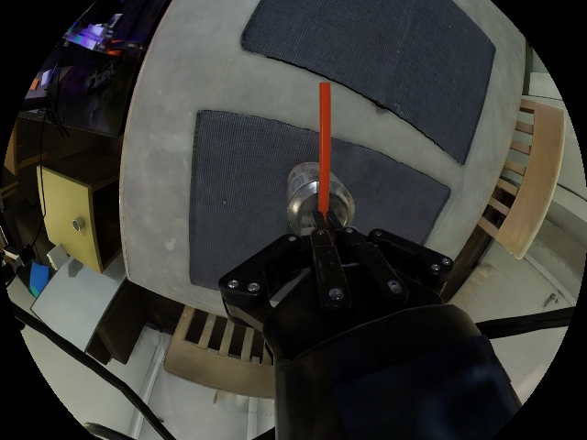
Which lies at the greater depth: the red orange tube at pixel <323, 192> or the chair at pixel <516, 244>?
[a] the chair
[b] the red orange tube
Answer: [a] the chair
what is distance of the spot at <171, 302> to the camera
[a] 543 centimeters
[b] 145 centimeters
[c] 281 centimeters
Answer: [b] 145 centimeters
please estimate depth for the spot at <265, 271>
[a] 5 centimeters
[b] 10 centimeters
Answer: [b] 10 centimeters
Let me know the depth of the spot at <70, 266>.
[a] 80 centimeters
[b] 52 centimeters
Answer: [a] 80 centimeters
Tell me the depth offset from the spot at <215, 115> to the spot at <277, 294>.
[a] 7 centimeters
[b] 15 centimeters
[c] 29 centimeters
Answer: [b] 15 centimeters
please estimate depth for the spot at <521, 203>
[a] 13 centimeters
[b] 28 centimeters
Answer: [b] 28 centimeters
